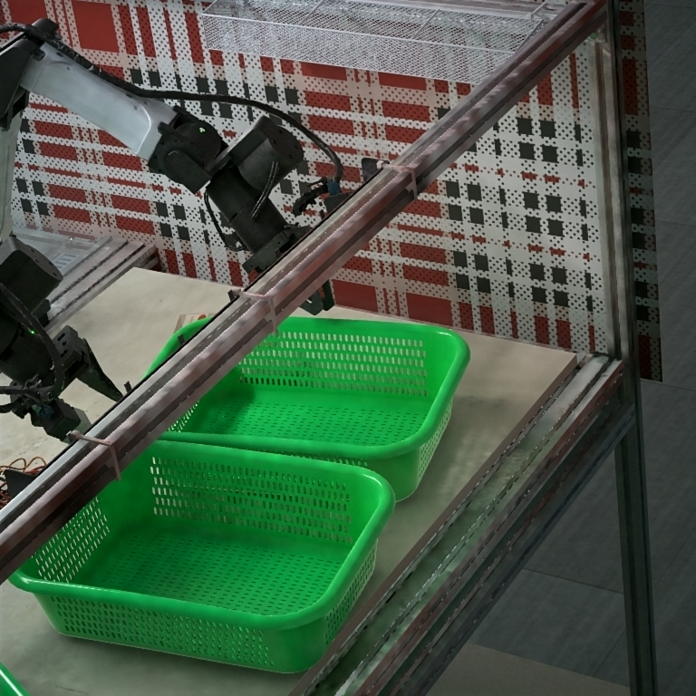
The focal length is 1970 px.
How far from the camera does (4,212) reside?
97.77 inches

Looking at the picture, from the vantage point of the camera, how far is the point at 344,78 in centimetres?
249.2

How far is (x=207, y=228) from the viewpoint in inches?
108.37

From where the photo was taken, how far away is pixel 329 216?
182.2 centimetres

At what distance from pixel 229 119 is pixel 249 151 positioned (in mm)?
304

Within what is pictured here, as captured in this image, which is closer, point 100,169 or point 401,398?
point 401,398

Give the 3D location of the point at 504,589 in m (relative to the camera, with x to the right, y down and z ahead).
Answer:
(0.177, 0.273, 2.228)

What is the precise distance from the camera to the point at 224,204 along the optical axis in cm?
237.0

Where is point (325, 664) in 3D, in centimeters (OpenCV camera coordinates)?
(-2.3, 32.4, 201.1)

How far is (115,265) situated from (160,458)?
2.144ft

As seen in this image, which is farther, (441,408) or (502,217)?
(502,217)

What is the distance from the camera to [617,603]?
319.8 centimetres

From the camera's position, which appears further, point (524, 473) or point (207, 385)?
point (524, 473)

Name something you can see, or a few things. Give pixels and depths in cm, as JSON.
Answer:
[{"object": "green basket", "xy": [356, 426], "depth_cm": 234.3}]

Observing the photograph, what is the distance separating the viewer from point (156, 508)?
221.2 cm

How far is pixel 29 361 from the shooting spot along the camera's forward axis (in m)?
2.152

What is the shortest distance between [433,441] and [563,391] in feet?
0.736

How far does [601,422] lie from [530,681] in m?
0.534
